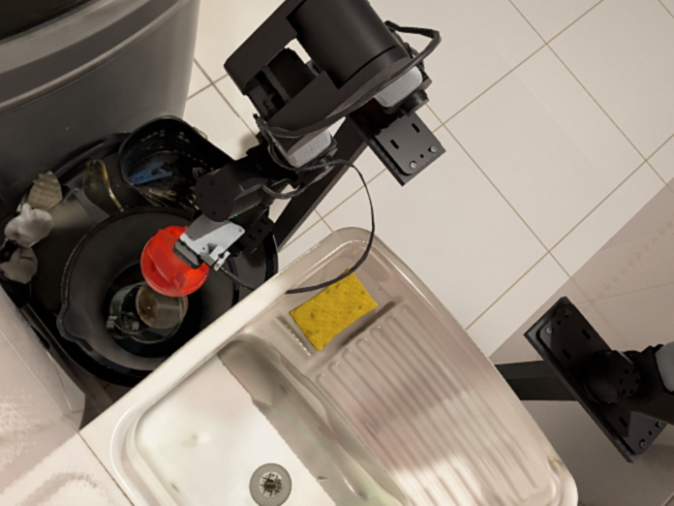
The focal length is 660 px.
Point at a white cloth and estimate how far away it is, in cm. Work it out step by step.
Position in the image: (22, 264)
Opposite edges: (10, 279), (36, 208)
Apparent size = √((36 - 10)² + (279 - 208)²) = 76 px
Physical size ≈ 13.3 cm
Depth = focal length · physical size / apparent size = 660 · 13.3 / 76 = 115.5 cm
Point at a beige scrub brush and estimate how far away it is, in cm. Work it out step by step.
Position in the image: (41, 192)
Opposite edges: (35, 179), (51, 205)
Apparent size = √((51 - 35)² + (205 - 179)²) = 31 px
Physical size ≈ 5.4 cm
Depth = focal length · physical size / apparent size = 660 · 5.4 / 31 = 115.0 cm
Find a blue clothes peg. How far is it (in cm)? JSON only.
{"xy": [145, 173], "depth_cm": 127.3}
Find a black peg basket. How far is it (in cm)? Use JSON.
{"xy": [144, 143], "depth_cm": 123.7}
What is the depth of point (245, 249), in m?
1.305
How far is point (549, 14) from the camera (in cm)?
220.2
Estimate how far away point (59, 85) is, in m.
0.969
